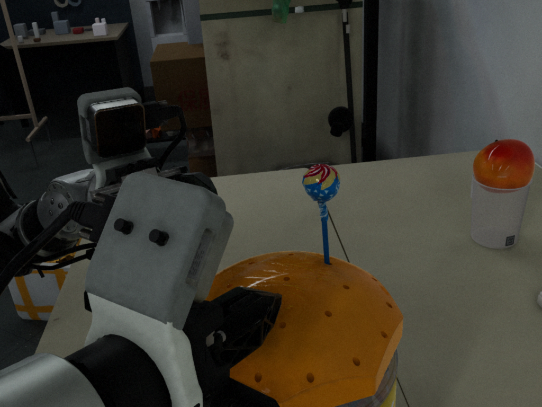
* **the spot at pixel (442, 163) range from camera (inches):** 41.5
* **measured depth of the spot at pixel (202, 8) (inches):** 51.2
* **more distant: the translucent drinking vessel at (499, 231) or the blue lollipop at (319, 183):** translucent drinking vessel
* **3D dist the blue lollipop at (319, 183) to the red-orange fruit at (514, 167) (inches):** 18.6
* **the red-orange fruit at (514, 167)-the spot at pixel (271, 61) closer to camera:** red-orange fruit at (514, 167)
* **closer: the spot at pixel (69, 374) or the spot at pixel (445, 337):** spot at pixel (69, 374)
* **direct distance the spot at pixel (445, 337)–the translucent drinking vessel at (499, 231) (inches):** 8.4
